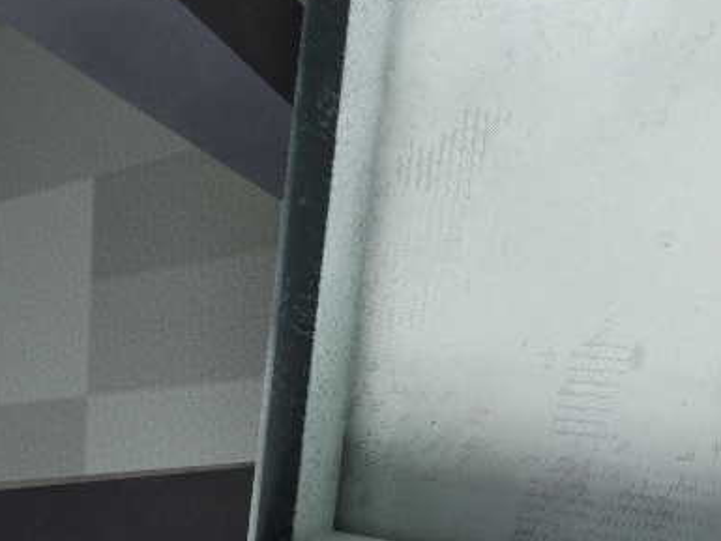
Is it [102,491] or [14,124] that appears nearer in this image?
[102,491]

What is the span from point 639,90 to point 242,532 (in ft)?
1.315

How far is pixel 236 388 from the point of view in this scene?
116.5 centimetres

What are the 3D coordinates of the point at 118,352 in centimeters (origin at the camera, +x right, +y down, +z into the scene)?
(-50.6, 17.9, 130.4)

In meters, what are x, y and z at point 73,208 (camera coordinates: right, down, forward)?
(-0.652, -0.133, 1.456)

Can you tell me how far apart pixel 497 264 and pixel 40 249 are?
4.766 feet

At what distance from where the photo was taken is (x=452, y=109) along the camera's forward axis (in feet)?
0.932

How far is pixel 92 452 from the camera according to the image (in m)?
1.272

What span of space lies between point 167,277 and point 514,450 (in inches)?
45.48

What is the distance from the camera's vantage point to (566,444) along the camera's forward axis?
23.0 centimetres

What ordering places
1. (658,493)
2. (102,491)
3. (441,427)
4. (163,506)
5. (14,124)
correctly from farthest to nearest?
(14,124) > (163,506) > (102,491) > (441,427) > (658,493)

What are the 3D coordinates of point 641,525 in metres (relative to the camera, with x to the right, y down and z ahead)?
(0.102, 0.093, 0.213)

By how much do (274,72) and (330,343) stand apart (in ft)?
1.483

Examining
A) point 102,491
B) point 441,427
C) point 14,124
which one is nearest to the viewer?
point 441,427

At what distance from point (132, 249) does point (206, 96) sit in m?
0.801

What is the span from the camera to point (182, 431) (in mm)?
1192

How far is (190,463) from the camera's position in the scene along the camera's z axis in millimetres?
1168

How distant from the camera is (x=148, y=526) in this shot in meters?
0.379

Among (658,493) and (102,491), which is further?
(102,491)

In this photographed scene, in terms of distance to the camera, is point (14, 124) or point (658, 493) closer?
point (658, 493)

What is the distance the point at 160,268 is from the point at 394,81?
3.618ft

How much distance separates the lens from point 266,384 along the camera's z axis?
0.212m

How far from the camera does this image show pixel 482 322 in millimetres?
255
